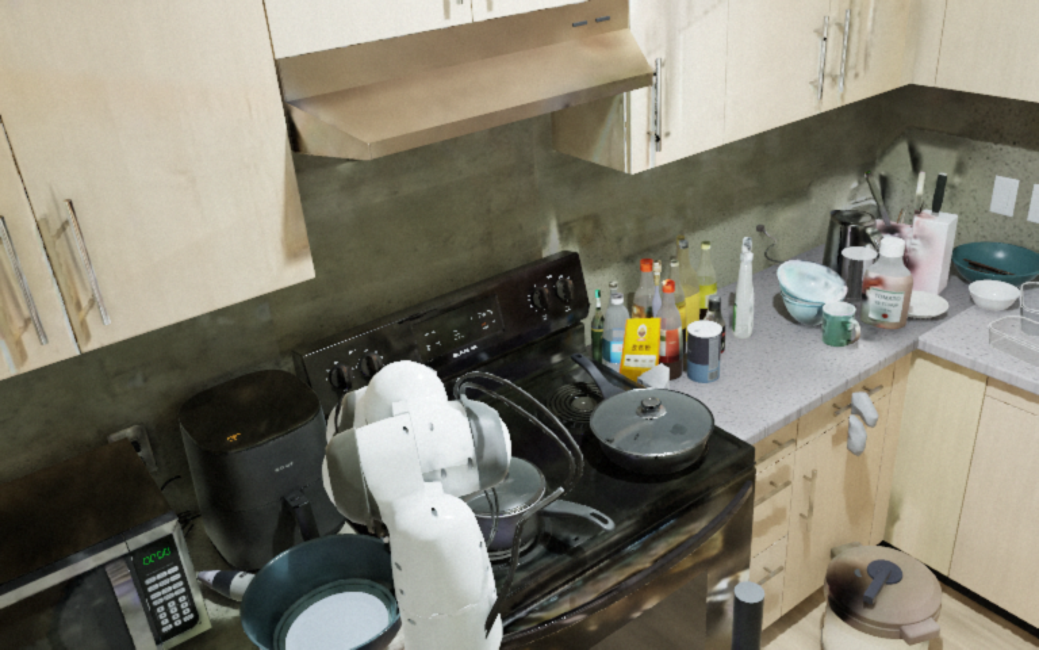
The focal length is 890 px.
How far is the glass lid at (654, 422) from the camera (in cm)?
192.4
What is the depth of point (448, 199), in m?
2.076
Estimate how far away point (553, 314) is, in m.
2.220
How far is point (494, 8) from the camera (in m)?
1.644
